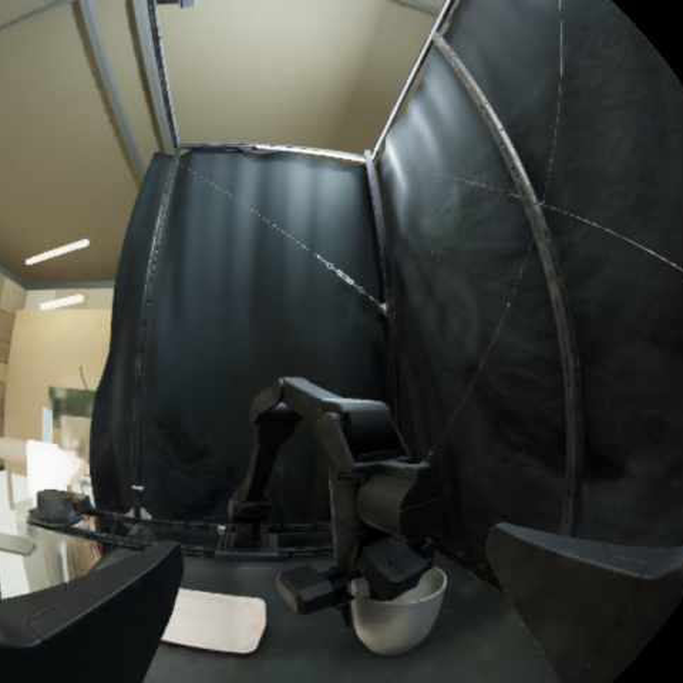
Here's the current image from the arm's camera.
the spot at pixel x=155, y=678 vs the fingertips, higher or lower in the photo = lower
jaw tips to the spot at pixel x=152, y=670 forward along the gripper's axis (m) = 0.150
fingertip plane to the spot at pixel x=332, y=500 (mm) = 239
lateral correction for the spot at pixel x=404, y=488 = right
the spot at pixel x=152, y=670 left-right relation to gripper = left
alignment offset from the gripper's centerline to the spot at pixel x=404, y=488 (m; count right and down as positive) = (0.075, 0.054)
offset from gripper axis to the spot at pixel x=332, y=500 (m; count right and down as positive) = (0.026, 0.099)
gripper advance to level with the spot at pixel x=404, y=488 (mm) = 159
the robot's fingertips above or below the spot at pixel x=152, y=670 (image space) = above
